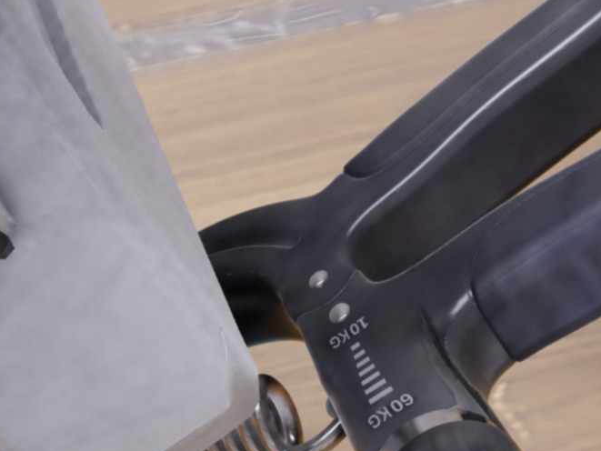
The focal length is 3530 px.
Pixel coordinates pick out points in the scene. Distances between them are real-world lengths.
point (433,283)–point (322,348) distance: 0.8 inches
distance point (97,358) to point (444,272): 3.5 inches
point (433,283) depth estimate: 21.8 inches
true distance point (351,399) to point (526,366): 8.5 inches
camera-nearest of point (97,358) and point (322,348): Point (97,358)
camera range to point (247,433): 21.9 inches
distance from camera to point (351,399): 21.3 inches
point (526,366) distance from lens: 29.6 inches
